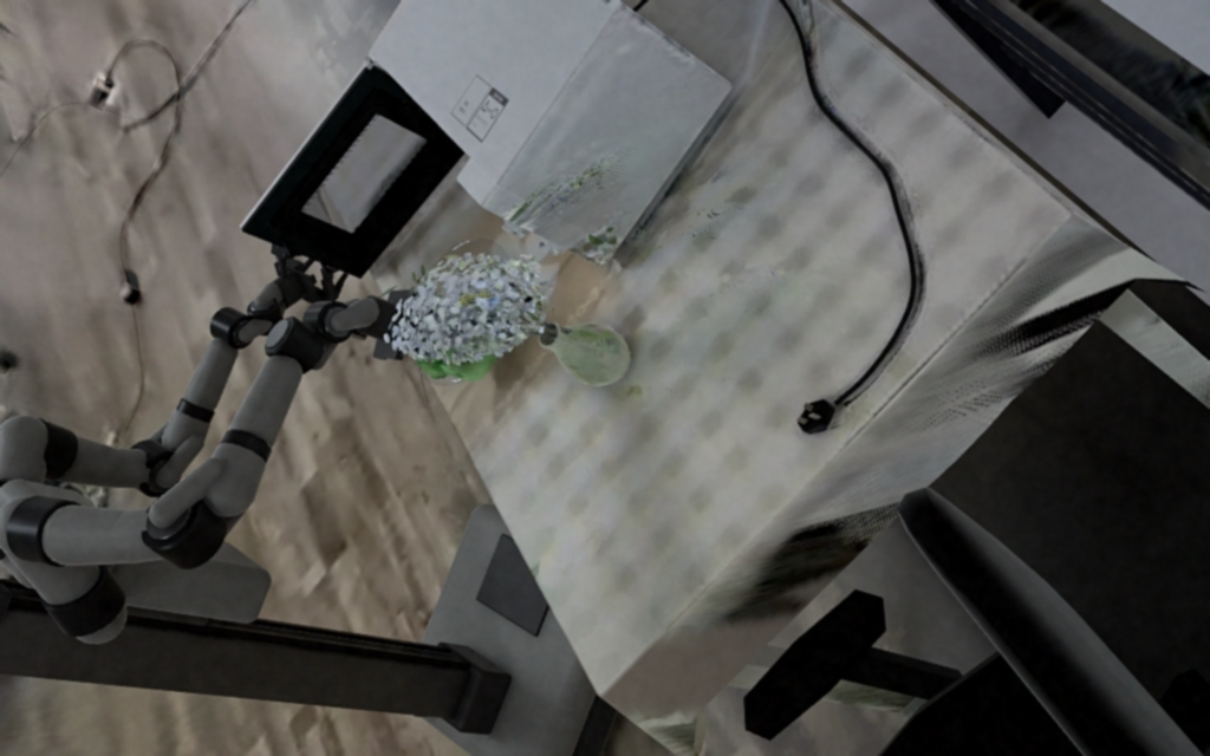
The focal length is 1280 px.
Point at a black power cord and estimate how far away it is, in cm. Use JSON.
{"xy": [899, 221], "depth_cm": 152.9}
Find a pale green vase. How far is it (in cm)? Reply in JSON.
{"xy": [587, 341], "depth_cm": 170.5}
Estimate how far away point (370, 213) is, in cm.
212.8
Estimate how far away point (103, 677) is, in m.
1.96
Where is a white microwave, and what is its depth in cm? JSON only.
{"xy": [606, 113], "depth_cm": 166.1}
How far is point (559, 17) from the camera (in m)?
1.64
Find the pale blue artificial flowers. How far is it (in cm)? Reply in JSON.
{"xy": [473, 324], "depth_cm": 160.5}
